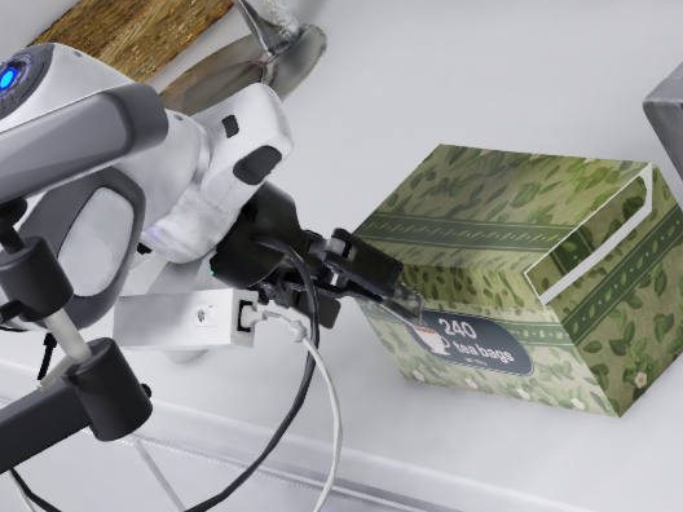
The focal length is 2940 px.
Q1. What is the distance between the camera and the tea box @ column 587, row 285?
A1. 2.00 m

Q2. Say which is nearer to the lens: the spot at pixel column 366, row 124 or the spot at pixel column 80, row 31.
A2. the spot at pixel column 366, row 124

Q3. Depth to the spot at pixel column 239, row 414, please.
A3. 2.33 m

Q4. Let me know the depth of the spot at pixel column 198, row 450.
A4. 2.46 m

